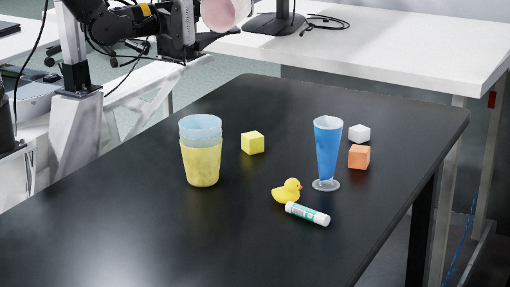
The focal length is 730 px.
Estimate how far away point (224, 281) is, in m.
1.058
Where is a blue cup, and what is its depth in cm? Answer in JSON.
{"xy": [330, 147], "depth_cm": 127.6}
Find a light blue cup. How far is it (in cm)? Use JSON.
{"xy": [207, 124], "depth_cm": 132.8}
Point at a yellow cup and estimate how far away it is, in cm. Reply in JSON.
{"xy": [204, 169], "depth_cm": 129.7}
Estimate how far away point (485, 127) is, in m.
2.354
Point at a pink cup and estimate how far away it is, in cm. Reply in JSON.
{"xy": [228, 8], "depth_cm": 140.9}
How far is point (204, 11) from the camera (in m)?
1.356
